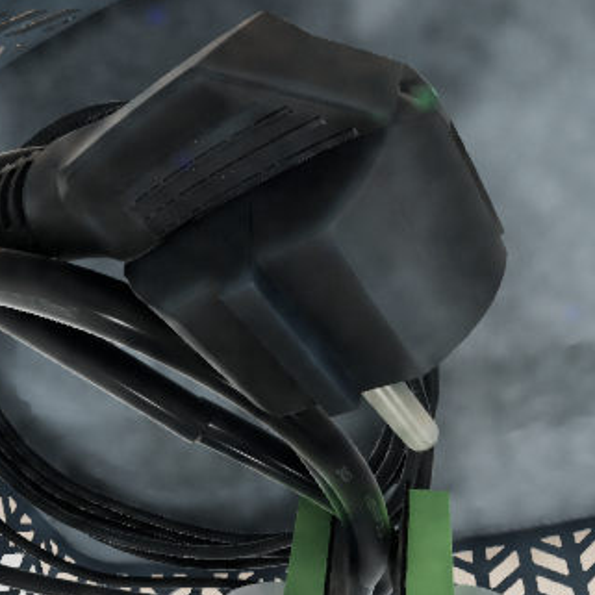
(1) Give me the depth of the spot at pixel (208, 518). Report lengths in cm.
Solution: It's 19.3 centimeters away.
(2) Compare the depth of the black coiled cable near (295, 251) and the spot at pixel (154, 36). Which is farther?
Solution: Farther: the spot at pixel (154, 36)
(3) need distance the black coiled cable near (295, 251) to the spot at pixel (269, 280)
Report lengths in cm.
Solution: About 0.4 centimeters apart.
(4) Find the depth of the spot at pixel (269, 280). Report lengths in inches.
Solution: The camera is 1.7 inches from the spot at pixel (269, 280).
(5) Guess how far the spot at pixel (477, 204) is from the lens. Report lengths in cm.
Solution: It's 4.7 centimeters away.
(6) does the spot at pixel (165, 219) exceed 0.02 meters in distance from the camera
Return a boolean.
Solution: True
